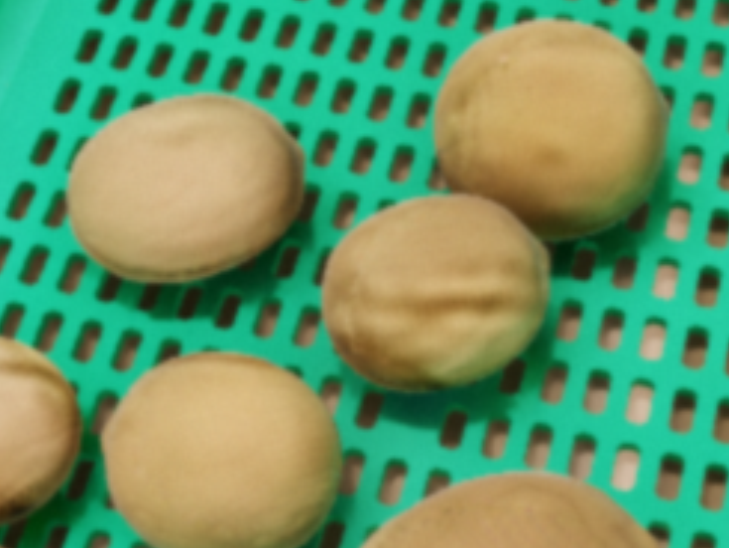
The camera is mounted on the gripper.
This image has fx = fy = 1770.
Prompt: Along the viewing direction, how far away is the point at (313,31)? In cm, please. Just the number.
Response: 32.8

Prompt: Where along the depth axis is the point at (102,364), counting from the camera? In cm, please. Just the number.
Response: 29.6

Prompt: Which is further off, the point at (647,519) or the point at (611,10)?
Response: point at (611,10)

Prompt: Along the viewing direction, how far away is the point at (13,364)? In cm, please. Just the number.
Response: 26.7

Prompt: So how far away from us is the point at (287,498) in this picture? In cm, please. Just the number.
Response: 25.7

Prompt: Q: distance between the point at (102,364) and the point at (611,10)? In cm, please. Just the number.
Response: 11.5

Prompt: Give me the depth of the point at (459,320). In cm, please. Just the number.
Response: 26.7

